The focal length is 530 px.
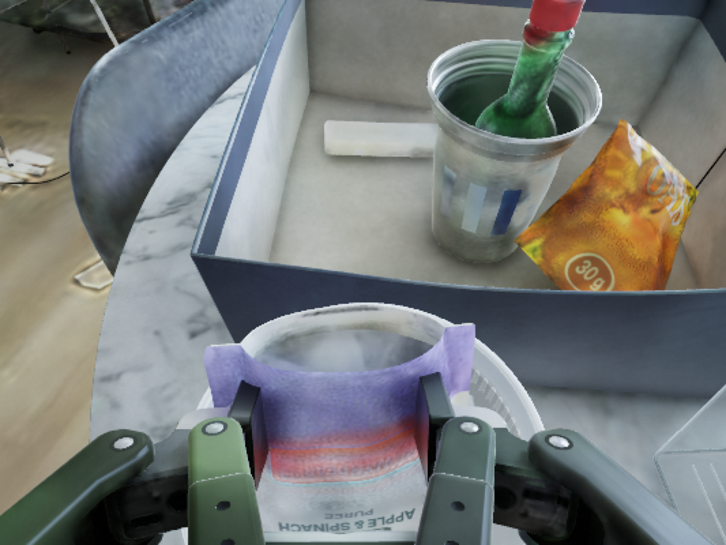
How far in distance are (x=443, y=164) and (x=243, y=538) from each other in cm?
28.2

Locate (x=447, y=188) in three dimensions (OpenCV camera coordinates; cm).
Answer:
(5.4, -5.4, 34.2)

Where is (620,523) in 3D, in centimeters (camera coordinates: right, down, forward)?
(4.6, 4.5, 9.6)

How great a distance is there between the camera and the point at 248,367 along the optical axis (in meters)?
0.14

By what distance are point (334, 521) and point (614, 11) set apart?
0.42m

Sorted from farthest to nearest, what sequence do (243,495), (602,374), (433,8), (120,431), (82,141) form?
(82,141) > (433,8) > (602,374) > (120,431) > (243,495)

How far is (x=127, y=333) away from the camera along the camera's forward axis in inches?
14.20

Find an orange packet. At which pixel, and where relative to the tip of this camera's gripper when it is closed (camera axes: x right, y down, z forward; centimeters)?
[604, 213], offset (14.2, -6.7, 13.6)

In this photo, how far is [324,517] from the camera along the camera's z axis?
0.17 metres

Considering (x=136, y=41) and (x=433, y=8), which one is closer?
(x=433, y=8)

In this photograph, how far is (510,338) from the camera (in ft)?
0.89

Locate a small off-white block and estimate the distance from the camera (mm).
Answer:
[414,134], 444 mm

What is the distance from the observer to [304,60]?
1.475ft

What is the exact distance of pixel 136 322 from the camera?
1.201 ft

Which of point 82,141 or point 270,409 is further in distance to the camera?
point 82,141

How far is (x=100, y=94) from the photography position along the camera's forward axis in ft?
1.53

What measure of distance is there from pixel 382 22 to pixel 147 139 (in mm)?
255

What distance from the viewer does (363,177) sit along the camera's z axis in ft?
1.44

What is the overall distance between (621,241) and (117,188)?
431mm
